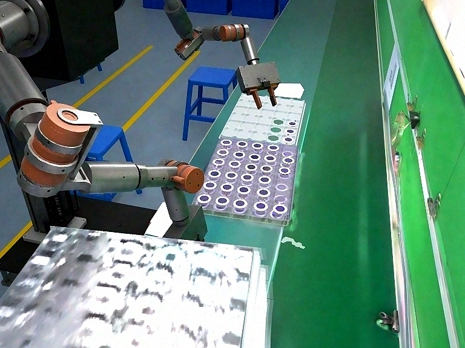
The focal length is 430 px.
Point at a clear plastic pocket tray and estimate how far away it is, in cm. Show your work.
Location: (277, 196)
Opposite edges: (205, 172), (295, 183)
Apparent span = √((295 − 205)² + (183 − 172)²) = 91 px
Real span ≈ 30.4 cm
Distance from the camera = focal length × real span ÷ apparent span = 430 × 30.4 ÷ 91 = 143.6 cm
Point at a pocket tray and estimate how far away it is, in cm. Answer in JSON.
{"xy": [261, 220], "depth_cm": 130.5}
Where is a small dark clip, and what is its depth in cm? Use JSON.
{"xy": [389, 320], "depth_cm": 101.7}
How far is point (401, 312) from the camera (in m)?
1.017
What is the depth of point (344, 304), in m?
1.061
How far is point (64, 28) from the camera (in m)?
1.105
